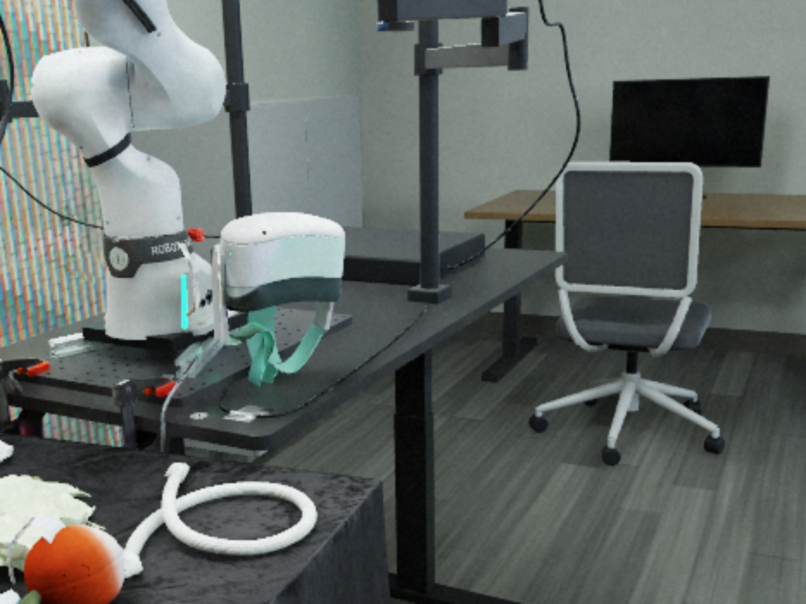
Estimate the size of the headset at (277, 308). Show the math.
Physical size ≈ 21.9 cm
Edges: (277, 212), (277, 371)
Apparent size = 371 - 212 = 159 px
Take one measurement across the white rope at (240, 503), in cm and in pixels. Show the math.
Physical size ≈ 16.1 cm
Edges: (143, 521), (303, 493)
Apparent size = √((303 - 143)² + (521 - 493)²) = 162 px
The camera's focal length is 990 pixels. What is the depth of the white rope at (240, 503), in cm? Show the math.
Distance from the camera = focal length × physical size / apparent size = 990 × 16.1 / 162 = 98.4 cm
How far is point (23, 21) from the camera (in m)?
2.603
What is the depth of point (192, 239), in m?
1.435
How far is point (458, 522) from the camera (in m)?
2.942
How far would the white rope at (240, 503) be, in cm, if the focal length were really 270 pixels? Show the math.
Distance from the camera = focal length × physical size / apparent size = 270 × 16.1 / 162 = 26.8 cm
